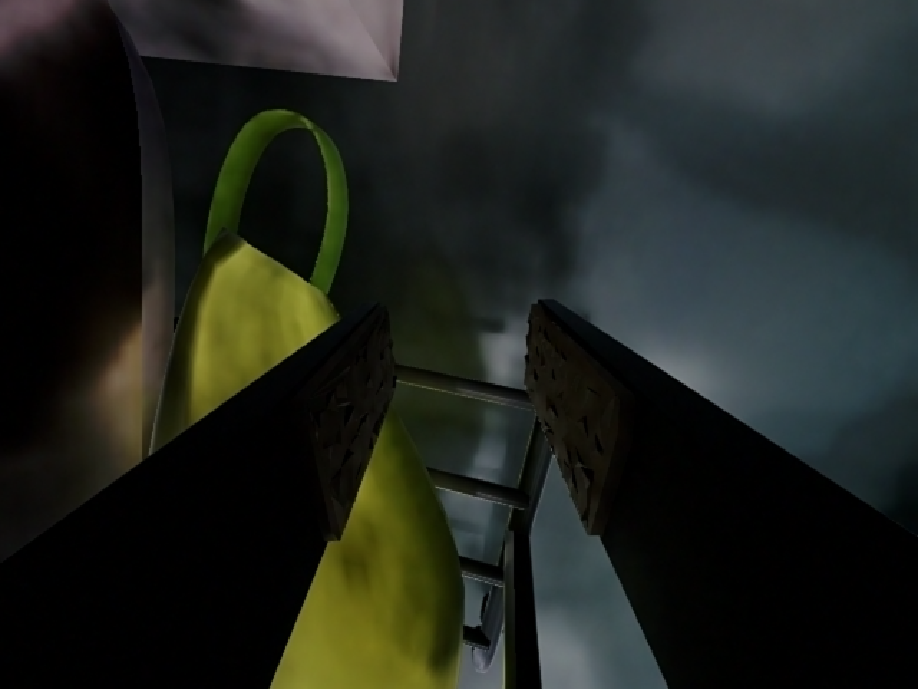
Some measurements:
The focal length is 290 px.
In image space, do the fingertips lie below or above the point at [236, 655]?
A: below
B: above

B: above

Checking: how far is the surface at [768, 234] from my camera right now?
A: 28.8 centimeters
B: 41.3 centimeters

A: 28.8 centimeters

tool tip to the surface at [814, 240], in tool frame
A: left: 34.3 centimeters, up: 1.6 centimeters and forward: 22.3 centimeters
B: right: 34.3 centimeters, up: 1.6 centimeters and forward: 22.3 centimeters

B: right: 34.3 centimeters, up: 1.6 centimeters and forward: 22.3 centimeters

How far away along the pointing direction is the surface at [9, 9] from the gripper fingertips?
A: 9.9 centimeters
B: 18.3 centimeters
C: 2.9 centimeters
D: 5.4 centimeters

A: 9.9 centimeters

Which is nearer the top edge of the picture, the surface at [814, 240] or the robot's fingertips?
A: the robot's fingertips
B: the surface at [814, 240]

B: the surface at [814, 240]

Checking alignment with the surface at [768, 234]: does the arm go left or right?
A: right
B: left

A: right

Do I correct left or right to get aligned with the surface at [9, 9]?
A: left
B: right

A: left

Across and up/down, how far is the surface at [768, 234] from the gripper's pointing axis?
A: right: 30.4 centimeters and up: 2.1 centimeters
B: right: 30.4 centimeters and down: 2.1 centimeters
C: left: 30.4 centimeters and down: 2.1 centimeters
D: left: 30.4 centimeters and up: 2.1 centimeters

A: right: 30.4 centimeters and up: 2.1 centimeters

